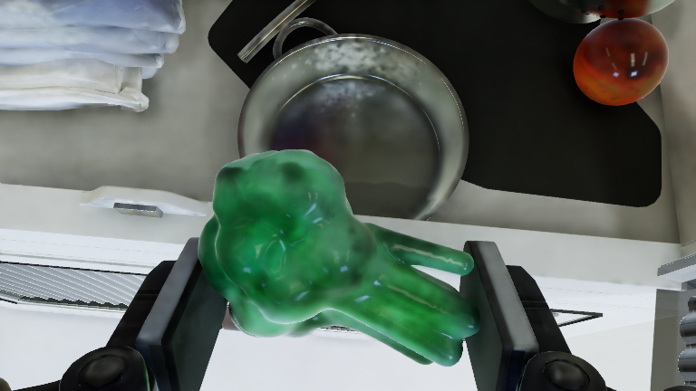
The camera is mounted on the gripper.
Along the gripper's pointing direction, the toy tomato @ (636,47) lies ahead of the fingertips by 11 cm.
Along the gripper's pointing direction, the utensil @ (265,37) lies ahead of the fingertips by 13 cm.
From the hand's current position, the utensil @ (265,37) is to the left.
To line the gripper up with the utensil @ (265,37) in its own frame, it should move 3 cm left and 3 cm up.
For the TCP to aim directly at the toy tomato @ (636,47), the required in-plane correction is 12 cm right and 3 cm up.
